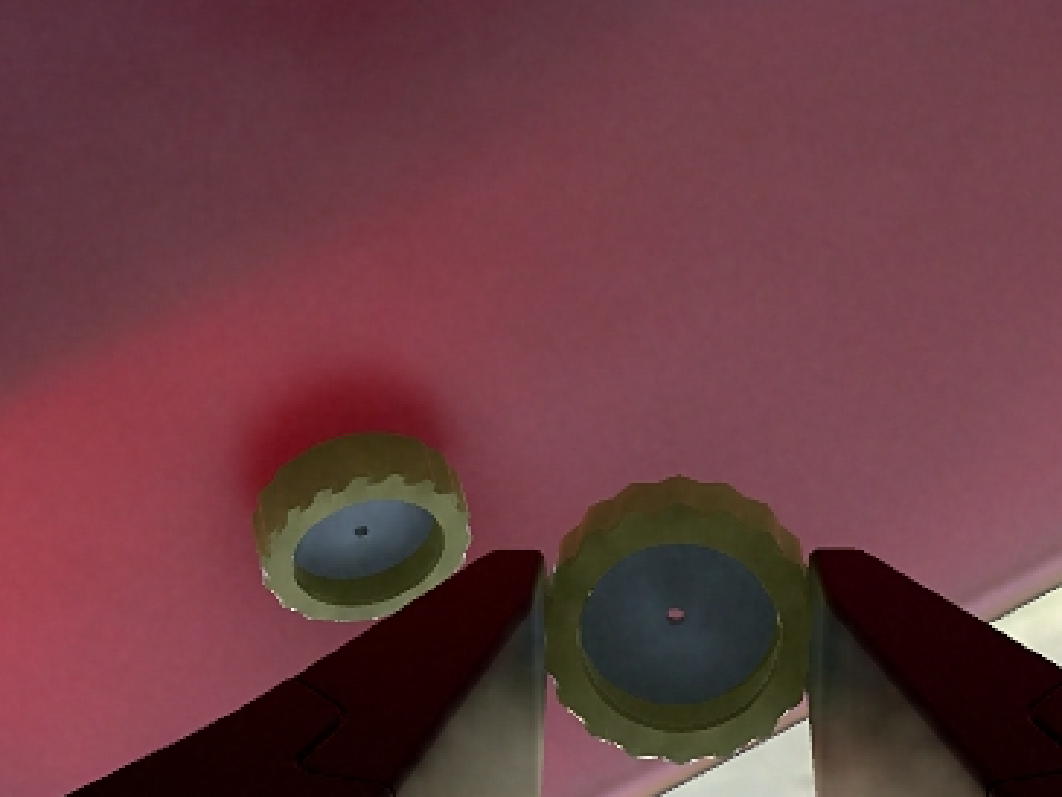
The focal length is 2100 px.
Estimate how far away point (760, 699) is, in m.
0.155
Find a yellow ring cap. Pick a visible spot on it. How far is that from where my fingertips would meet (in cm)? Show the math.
Where the fingertips would meet: pixel (691, 590), depth ≈ 15.8 cm
Yellow ring cap: pixel (644, 504), depth ≈ 15.3 cm
Ahead = object depth - fingertip depth = 15.3 - 15.8 = -0.5 cm
Right of the fingertips ≈ -0.4 cm
Down from the fingertips ≈ -0.7 cm
Total distance = √(ahead² + right² + down²) = √((-0.5)² + (-0.4)² + (-0.7)²) = 0.9 cm
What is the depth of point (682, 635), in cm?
15.7
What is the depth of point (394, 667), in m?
0.124
